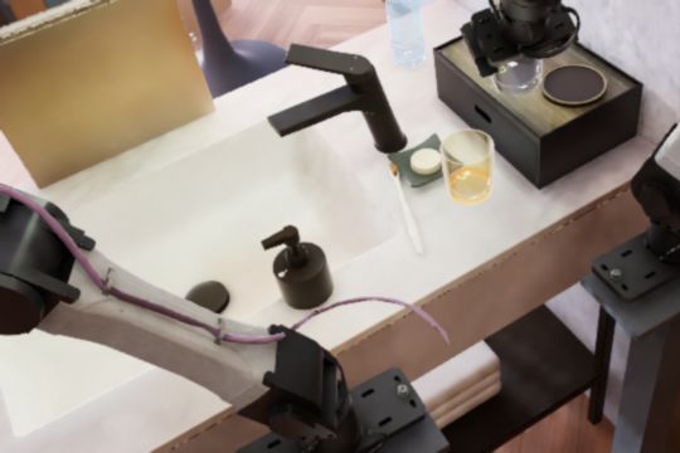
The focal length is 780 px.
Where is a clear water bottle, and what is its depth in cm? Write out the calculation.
Location: (412, 20)
Opposite edges: (389, 35), (424, 31)
Size in the image = √((424 - 389)² + (35 - 31)²) = 35 px
Real size ≈ 5.7 cm
Distance = focal length × real size / size in the image = 780 × 5.7 / 35 = 127.0 cm
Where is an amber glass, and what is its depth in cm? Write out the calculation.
Location: (464, 170)
Opposite edges: (467, 129), (467, 203)
Size in the image = 203 - 129 = 74 px
Real size ≈ 10.1 cm
Distance = focal length × real size / size in the image = 780 × 10.1 / 74 = 106.5 cm
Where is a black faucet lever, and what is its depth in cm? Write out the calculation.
Location: (357, 69)
Opposite edges: (288, 48), (372, 74)
Size in the image = √((372 - 288)² + (74 - 48)²) = 88 px
Real size ≈ 12.1 cm
Distance = focal length × real size / size in the image = 780 × 12.1 / 88 = 107.2 cm
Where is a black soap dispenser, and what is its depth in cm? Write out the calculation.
Location: (315, 277)
Opposite edges: (278, 284), (329, 267)
Size in the image = √((329 - 278)² + (284 - 267)²) = 54 px
Real size ≈ 6.6 cm
Distance = focal length × real size / size in the image = 780 × 6.6 / 54 = 95.3 cm
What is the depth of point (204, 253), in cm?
125.5
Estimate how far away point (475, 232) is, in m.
1.046
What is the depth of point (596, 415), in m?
1.667
